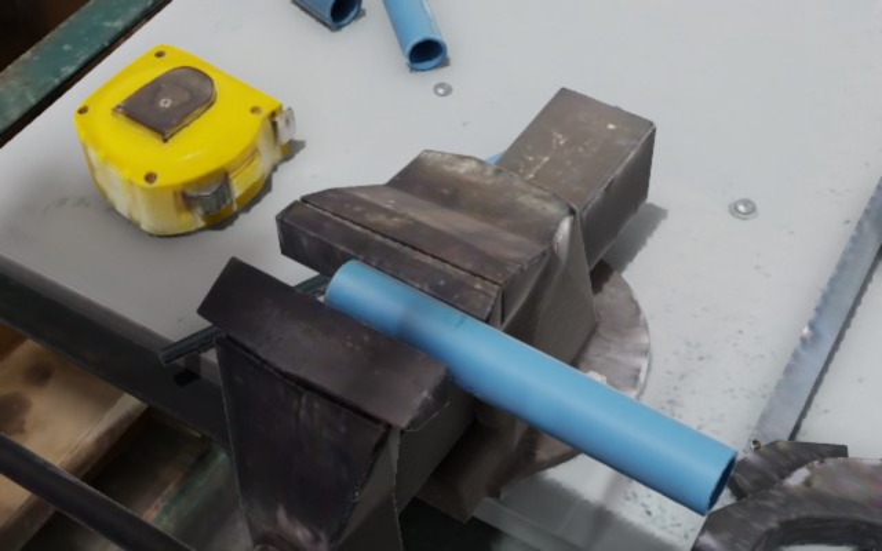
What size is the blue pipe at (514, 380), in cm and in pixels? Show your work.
Real span: about 13.4 cm
Edges: (327, 287), (726, 486)
Apparent span = sqrt((726 - 327)^2 + (486 - 287)^2) = 446 px
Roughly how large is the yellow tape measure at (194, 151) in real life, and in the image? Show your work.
Real span: about 8.7 cm
Edges: (104, 83), (252, 196)
Apparent span = sqrt((252 - 104)^2 + (196 - 83)^2) = 186 px
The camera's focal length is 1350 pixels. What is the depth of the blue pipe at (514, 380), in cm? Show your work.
Distance from the camera = focal length * real span / apparent span = 1350 * 13.4 / 446 = 40.6 cm
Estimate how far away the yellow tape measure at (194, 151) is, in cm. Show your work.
Distance from the camera = focal length * real span / apparent span = 1350 * 8.7 / 186 = 63.1 cm
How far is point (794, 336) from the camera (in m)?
0.555
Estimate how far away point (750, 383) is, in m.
0.540
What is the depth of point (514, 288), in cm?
43.1
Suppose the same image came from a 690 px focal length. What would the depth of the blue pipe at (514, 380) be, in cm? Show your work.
Distance from the camera = focal length * real span / apparent span = 690 * 13.4 / 446 = 20.7 cm
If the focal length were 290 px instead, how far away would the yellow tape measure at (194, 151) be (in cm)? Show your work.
Distance from the camera = focal length * real span / apparent span = 290 * 8.7 / 186 = 13.6 cm
